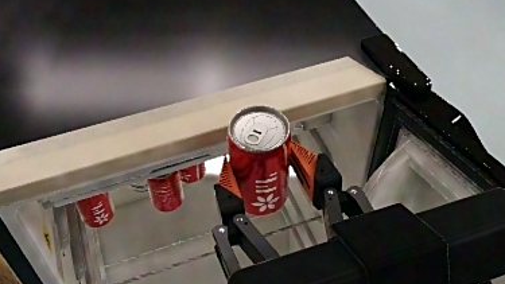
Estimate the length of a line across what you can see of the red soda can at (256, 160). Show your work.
Actual size ~ 5.2 cm
Endpoints: (229, 160), (289, 160)
Size in the image = 289 - 229 = 60 px
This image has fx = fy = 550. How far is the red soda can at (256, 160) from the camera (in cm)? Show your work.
Depth = focal length * actual size / size in the image = 550 * 5.2 / 60 = 47.7 cm
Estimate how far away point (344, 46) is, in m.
0.625
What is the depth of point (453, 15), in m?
1.943
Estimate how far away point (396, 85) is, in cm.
58.0
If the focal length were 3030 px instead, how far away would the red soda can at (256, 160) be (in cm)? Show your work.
Depth = focal length * actual size / size in the image = 3030 * 5.2 / 60 = 262.6 cm
